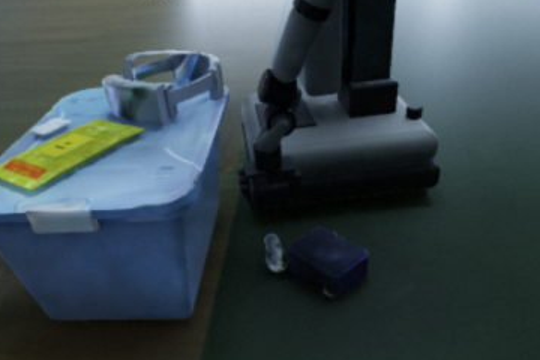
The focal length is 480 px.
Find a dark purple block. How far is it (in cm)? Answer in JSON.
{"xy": [335, 269], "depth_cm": 97.2}
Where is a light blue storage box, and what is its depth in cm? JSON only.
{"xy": [176, 248], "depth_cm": 84.9}
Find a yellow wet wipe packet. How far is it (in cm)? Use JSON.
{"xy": [27, 176], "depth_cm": 81.8}
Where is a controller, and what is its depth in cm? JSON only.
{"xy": [276, 264], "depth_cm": 106.4}
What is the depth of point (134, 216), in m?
0.754
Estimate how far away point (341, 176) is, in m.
1.212
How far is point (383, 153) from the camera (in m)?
1.175
